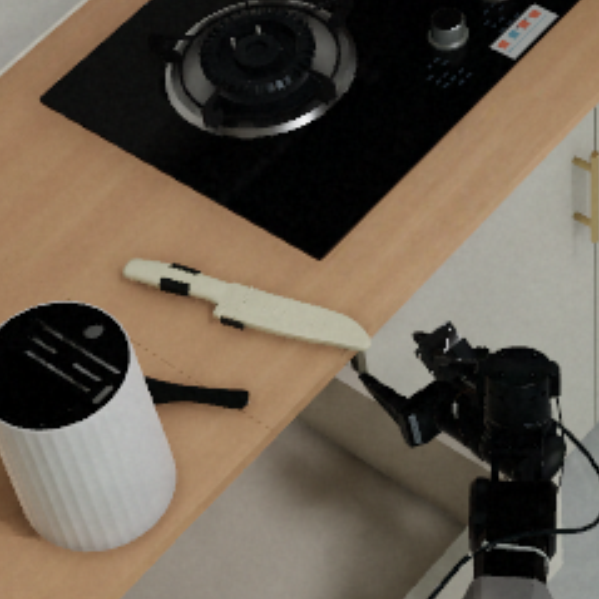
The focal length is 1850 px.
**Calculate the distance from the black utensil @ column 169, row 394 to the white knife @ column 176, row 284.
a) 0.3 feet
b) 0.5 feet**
b

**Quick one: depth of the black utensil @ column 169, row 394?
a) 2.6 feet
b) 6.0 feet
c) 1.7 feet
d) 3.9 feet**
b

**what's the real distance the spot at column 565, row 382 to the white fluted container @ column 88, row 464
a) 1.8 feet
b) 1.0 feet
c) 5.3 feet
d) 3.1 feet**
d

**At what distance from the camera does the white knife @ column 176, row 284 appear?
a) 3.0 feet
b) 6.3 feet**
b

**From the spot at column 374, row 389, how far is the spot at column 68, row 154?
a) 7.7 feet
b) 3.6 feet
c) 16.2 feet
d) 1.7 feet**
d

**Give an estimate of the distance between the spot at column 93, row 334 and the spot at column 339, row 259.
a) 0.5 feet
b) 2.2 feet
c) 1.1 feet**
c

